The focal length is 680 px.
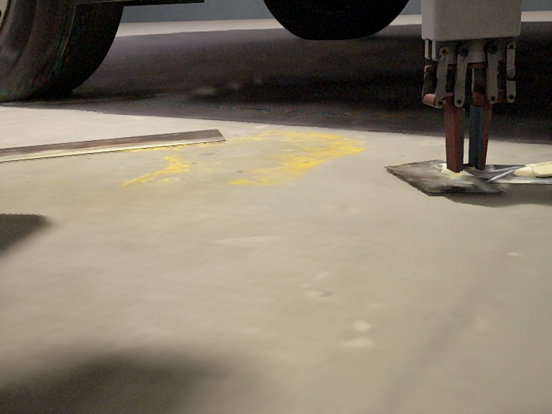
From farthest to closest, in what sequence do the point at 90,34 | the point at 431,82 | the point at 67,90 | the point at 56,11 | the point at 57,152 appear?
1. the point at 67,90
2. the point at 90,34
3. the point at 56,11
4. the point at 57,152
5. the point at 431,82

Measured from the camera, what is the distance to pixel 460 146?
2.090 ft

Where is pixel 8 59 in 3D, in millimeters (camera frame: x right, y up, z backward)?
(-520, 288, -1328)

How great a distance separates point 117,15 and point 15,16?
196 millimetres

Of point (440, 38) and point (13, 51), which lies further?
point (13, 51)

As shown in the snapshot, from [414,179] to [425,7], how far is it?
17.6 centimetres

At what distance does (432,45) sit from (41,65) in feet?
3.08

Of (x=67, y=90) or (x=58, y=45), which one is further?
(x=67, y=90)

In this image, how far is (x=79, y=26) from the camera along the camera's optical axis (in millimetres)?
1313

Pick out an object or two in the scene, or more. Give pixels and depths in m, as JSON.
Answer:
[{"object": "beige putty blob", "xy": [542, 167], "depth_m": 0.692}, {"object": "grey quadrilateral sheet", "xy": [462, 182], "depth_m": 0.680}, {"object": "long rusty brown strip", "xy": [95, 144], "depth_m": 0.962}]

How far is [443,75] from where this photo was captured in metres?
0.61

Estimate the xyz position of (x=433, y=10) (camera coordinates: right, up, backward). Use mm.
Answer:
(137, 171, -594)

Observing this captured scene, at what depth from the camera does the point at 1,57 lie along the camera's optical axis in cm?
134.1

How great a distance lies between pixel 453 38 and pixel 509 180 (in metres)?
0.17

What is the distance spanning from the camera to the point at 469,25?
595 millimetres

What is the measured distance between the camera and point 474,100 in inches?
25.49

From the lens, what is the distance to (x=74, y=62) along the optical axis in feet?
4.53

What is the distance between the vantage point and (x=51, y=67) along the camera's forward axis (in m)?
1.34
